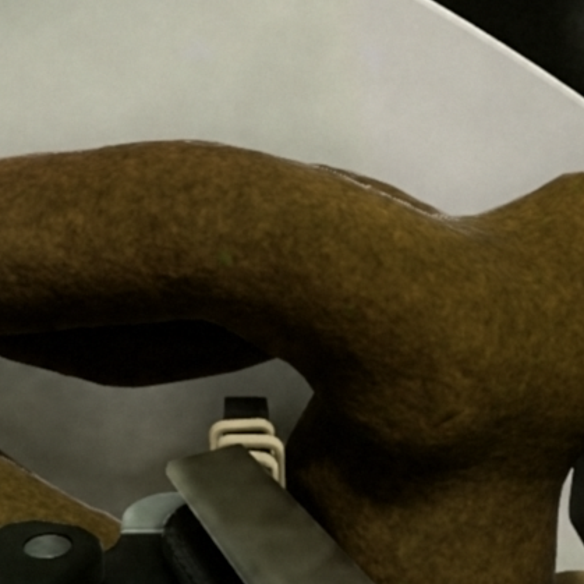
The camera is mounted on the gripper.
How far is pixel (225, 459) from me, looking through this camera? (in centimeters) 11.9cm
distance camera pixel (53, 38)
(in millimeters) 196mm
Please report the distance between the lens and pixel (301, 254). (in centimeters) 14.2cm
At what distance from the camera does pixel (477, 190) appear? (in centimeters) 20.8cm
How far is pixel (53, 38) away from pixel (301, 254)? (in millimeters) 82mm
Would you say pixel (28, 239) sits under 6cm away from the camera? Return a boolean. false
